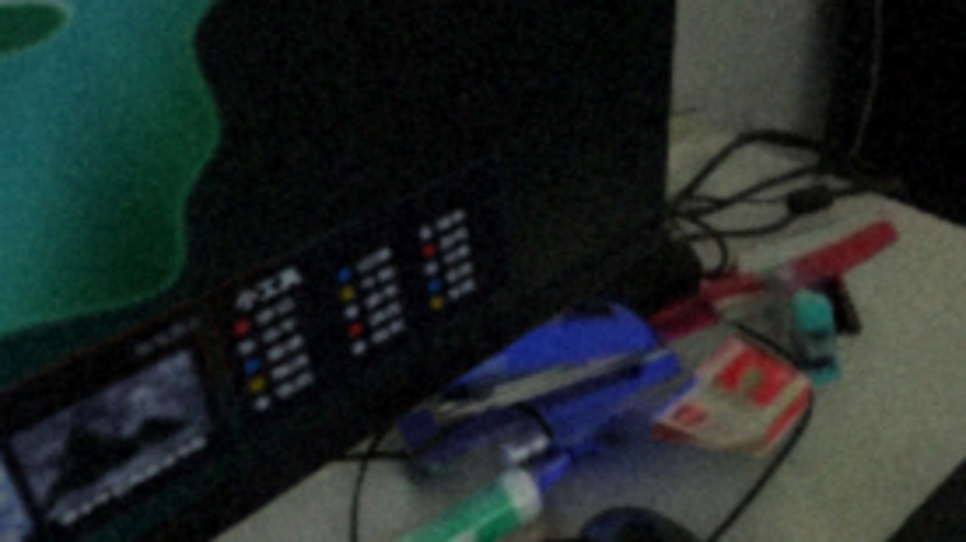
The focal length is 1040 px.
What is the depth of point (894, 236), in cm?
61.7
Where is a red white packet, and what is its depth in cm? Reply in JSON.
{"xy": [740, 403], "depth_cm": 46.2}
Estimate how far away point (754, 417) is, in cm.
45.4
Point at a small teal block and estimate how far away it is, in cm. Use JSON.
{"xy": [806, 326], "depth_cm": 49.8}
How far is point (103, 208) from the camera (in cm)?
23.7
